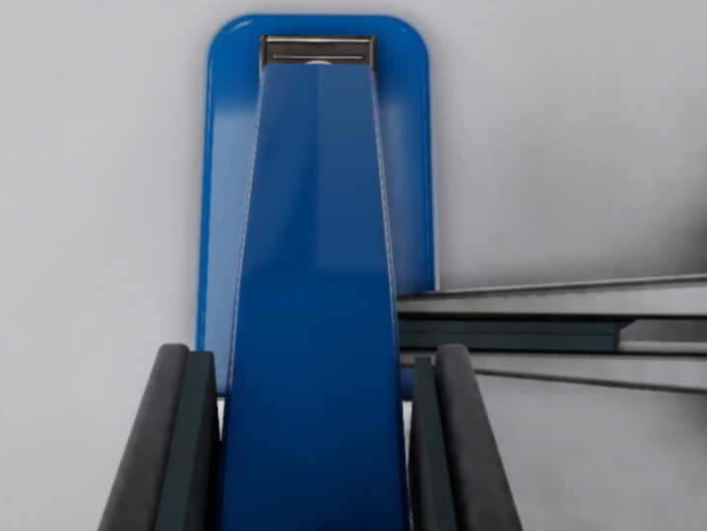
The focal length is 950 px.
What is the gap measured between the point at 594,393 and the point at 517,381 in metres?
0.018

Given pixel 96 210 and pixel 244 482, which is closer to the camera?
pixel 244 482

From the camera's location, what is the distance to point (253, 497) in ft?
0.361

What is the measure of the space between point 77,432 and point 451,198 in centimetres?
10.2

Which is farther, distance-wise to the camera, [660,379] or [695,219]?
[695,219]

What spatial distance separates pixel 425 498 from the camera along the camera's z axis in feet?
0.355

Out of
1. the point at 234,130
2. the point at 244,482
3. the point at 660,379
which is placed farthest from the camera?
the point at 234,130

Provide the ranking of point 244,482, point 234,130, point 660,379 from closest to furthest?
point 244,482
point 660,379
point 234,130

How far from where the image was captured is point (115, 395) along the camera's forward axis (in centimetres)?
21.8

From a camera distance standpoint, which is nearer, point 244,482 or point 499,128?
point 244,482

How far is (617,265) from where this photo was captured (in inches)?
8.74

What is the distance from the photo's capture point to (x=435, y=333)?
18.6 cm

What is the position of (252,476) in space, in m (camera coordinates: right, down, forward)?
(-0.012, 0.025, 0.112)

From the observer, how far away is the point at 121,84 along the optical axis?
0.218m

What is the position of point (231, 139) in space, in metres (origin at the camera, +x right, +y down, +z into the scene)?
(-0.027, -0.028, 0.208)

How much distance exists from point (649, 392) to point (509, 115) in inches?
2.82

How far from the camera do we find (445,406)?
0.113 metres

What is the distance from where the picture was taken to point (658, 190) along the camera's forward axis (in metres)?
0.222

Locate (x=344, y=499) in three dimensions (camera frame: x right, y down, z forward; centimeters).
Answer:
(-0.1, 2.7, 11.0)

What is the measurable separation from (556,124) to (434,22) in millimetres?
37

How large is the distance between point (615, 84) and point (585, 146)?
0.016 meters

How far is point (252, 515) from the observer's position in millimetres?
108
